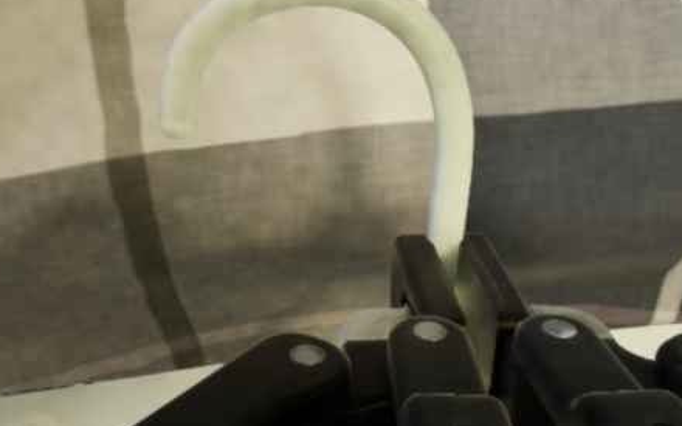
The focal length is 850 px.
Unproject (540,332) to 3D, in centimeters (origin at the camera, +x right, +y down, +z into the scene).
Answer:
(2.8, 1.7, 12.3)

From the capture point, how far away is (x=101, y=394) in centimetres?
31.1

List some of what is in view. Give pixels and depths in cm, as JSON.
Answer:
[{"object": "white hanger", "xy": [459, 155], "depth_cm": 15.2}]

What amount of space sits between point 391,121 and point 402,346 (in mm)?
93

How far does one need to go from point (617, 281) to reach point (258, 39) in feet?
0.382

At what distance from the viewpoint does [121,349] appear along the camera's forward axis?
23.8 cm

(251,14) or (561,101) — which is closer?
(251,14)

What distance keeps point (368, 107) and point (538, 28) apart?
44 mm

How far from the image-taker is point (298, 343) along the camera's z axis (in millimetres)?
119

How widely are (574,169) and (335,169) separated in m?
0.058

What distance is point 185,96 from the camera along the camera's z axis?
14.3cm

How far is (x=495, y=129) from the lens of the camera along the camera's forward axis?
20.5 cm

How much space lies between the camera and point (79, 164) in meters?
0.192

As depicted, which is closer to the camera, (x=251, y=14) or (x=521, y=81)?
(x=251, y=14)

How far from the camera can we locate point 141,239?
205 millimetres

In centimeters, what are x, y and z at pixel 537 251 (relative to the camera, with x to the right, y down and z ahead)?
(4.8, 1.0, 21.3)

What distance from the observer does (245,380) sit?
0.109 metres

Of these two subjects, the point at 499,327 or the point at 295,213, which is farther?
the point at 295,213
